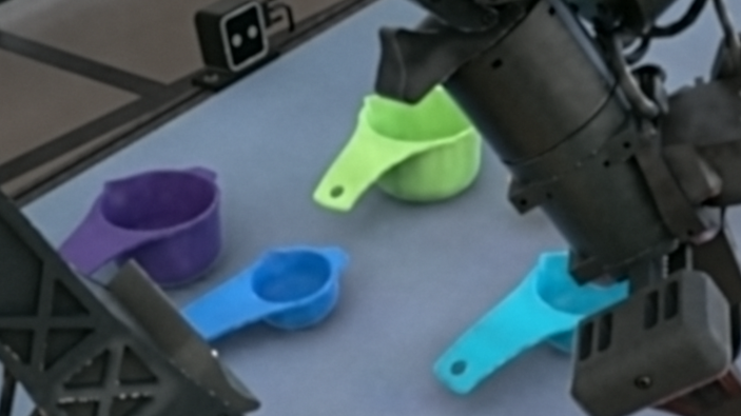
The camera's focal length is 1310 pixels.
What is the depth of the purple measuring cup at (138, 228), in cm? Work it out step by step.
Actual span ≈ 8.7 cm
Edge pixels: (71, 233), (222, 223)
Span in pixels = √((222 − 71)² + (233 − 223)²) = 151 px
Distance = focal length × actual span ÷ span in pixels = 1310 × 8.7 ÷ 151 = 75.5 cm
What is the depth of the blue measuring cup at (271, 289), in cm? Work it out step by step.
Actual span ≈ 8.2 cm
Edge pixels: (195, 301), (337, 280)
Span in pixels = √((337 − 195)² + (301 − 280)²) = 144 px
Distance = focal length × actual span ÷ span in pixels = 1310 × 8.2 ÷ 144 = 74.6 cm
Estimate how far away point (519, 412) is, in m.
0.694
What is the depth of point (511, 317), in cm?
70.5
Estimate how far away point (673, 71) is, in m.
1.002
